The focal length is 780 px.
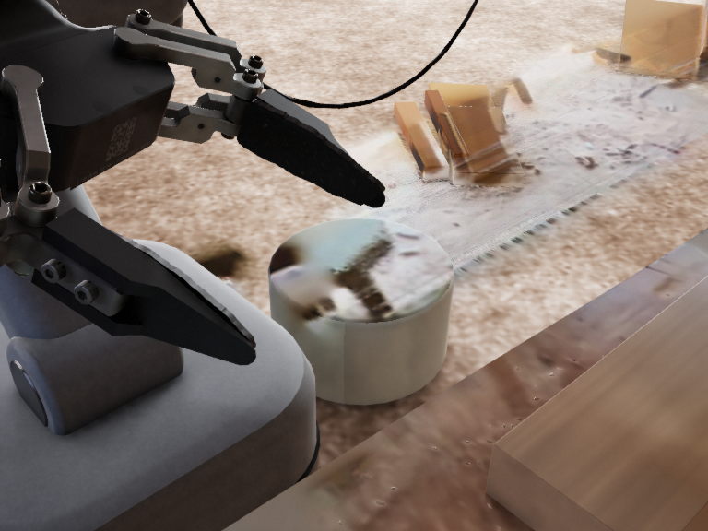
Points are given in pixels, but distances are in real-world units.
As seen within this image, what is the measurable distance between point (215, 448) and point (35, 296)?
0.998ft

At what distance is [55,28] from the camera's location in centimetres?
25.6

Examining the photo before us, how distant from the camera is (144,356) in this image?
1.047 m

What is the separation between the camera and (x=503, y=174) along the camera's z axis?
2118 mm

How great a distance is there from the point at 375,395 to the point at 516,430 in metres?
1.121

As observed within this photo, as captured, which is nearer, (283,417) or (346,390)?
(283,417)

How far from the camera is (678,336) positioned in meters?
0.365

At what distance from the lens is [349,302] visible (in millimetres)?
1367

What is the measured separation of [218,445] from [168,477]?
0.077m

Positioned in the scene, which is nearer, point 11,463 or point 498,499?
point 498,499

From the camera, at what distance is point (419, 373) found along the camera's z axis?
1441 millimetres

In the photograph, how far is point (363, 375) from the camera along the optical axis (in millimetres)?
1391

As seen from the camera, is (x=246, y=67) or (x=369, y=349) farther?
(x=369, y=349)

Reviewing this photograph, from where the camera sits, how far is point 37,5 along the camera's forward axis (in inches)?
9.83

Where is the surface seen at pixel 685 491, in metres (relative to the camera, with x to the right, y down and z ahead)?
(0.123, 0.084, 0.291)

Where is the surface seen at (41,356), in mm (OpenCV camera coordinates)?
(-393, 114, 985)

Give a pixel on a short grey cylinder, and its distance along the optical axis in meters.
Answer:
(370, 329), 1.332 meters

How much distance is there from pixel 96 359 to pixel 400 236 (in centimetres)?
70.8
